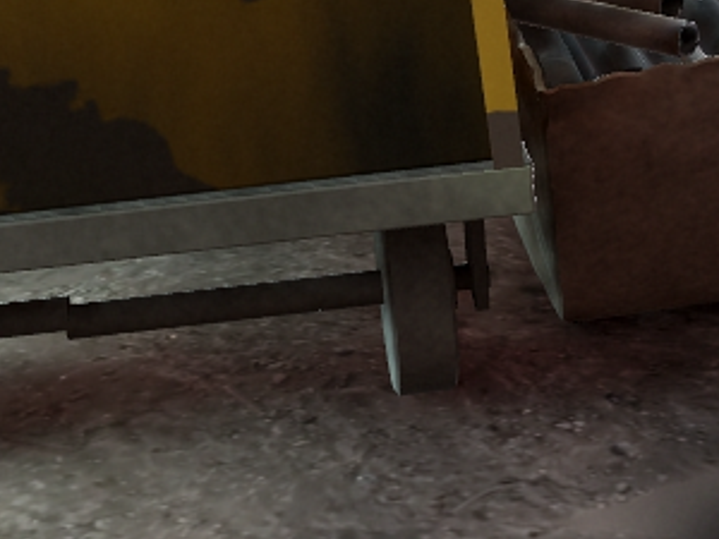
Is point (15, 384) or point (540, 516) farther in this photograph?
point (15, 384)

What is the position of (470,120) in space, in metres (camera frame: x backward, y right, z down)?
(-0.665, 0.043, -0.057)

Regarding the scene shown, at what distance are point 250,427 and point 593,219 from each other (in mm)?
180

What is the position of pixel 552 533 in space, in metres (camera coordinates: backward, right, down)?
(-0.690, 0.076, 0.104)

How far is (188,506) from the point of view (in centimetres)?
72.3

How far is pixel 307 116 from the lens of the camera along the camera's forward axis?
2.163 feet

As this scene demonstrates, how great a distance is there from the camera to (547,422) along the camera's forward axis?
29.97 inches

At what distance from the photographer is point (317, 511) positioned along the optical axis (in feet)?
2.343

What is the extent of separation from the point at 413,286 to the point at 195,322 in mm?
106

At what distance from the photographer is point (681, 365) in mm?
797

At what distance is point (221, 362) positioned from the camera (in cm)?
82.7

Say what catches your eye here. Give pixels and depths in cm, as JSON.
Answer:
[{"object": "rusty pipe", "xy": [684, 39], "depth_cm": 83.3}]

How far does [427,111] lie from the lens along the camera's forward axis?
66.2 cm

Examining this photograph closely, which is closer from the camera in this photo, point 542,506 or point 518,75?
point 542,506

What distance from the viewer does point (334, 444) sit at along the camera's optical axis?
2.486ft

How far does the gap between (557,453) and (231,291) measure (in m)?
0.160

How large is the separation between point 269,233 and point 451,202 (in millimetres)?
72
